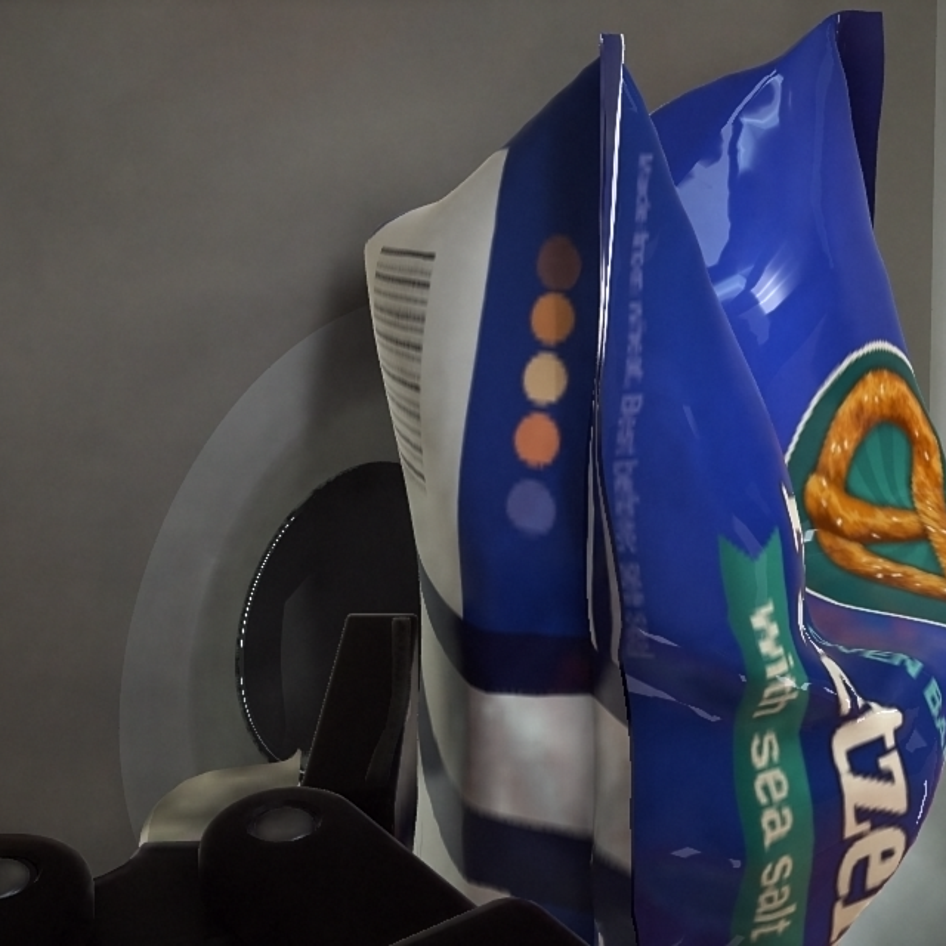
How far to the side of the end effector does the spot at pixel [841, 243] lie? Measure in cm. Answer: right: 1.7 cm
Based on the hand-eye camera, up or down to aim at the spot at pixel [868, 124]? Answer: up
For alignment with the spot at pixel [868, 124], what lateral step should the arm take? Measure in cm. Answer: right: 2.5 cm
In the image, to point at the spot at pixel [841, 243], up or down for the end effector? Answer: up
